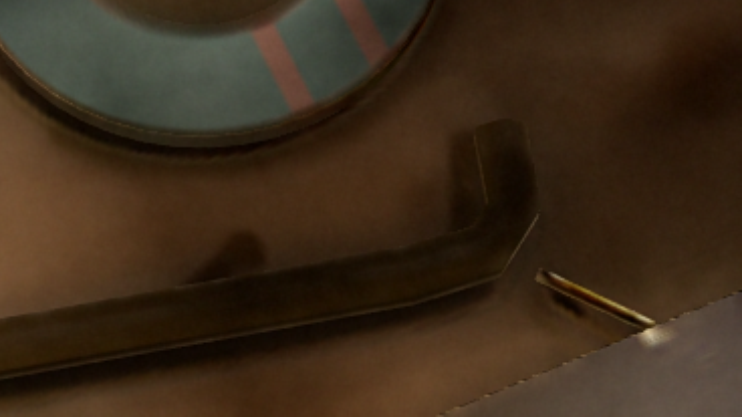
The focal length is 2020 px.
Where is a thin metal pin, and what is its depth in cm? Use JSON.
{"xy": [601, 303], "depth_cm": 36.9}
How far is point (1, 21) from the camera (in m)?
0.400
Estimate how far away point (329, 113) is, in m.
0.391
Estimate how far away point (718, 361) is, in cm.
36.2
